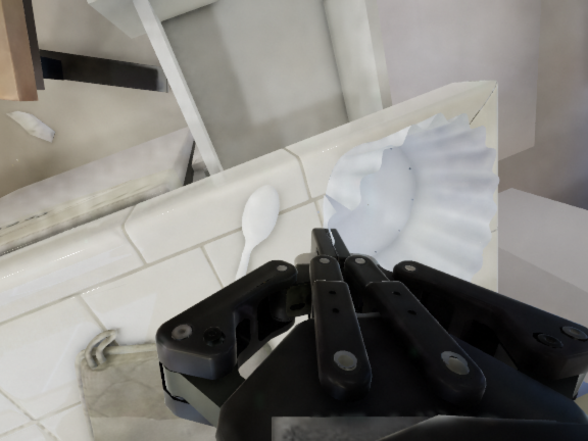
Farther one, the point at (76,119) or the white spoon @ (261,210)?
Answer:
The point at (76,119).
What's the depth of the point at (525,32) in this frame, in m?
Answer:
1.273 meters.
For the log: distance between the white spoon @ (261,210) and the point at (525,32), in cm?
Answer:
157.3 centimeters.
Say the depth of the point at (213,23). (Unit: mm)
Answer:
353 millimeters.
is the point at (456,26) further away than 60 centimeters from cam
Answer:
Yes.
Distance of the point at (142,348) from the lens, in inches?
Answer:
10.7 inches.
